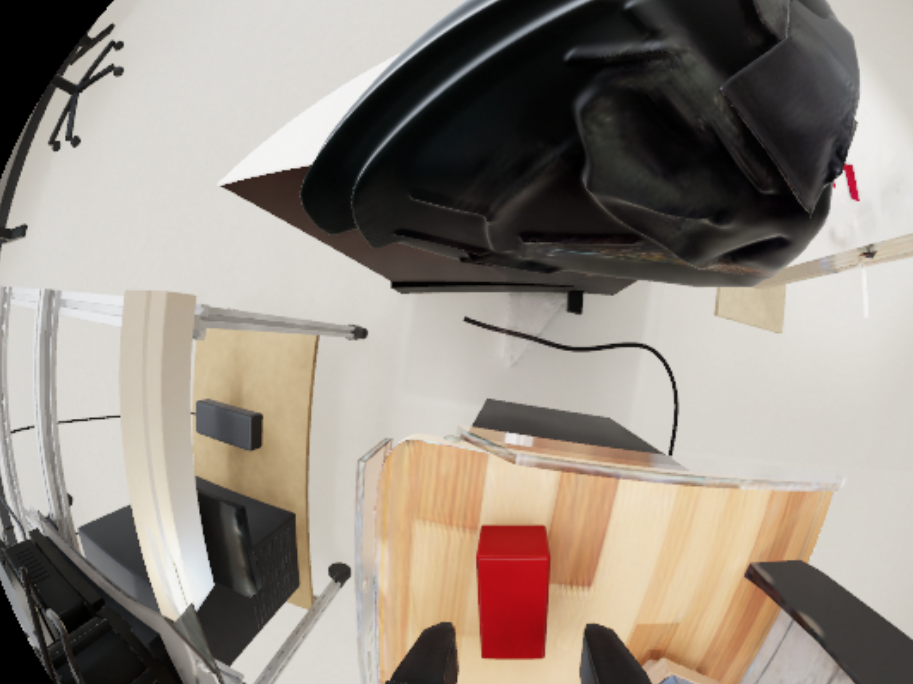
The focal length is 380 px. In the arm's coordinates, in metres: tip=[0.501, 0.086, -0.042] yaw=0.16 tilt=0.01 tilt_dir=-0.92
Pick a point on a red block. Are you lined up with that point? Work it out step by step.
Red block: pixel (514, 614)
Spot straight below the gripper: (518, 619)
Offset right in the picture ≈ -0.001 m
Offset up in the picture ≈ 0.003 m
Picture right, in the arm's axes = (cos(yaw), sin(yaw)) = (cos(0.16), sin(0.16)) = (0.987, 0.159)
Picture up, in the arm's axes = (-sin(yaw), cos(yaw)) = (-0.159, 0.987)
Move = offset right × picture right + offset up × picture up = -0.001 × (0.987, 0.159) + 0.003 × (-0.159, 0.987) = (-0.001, 0.003) m
Goal = tip + move = (0.501, 0.086) + (-0.001, 0.003) = (0.500, 0.089) m
Distance to move = √((-0.001)² + 0.003²) = 0.003 m
Lined up (within 0.02 m)? 0.003 < 0.02, so yes
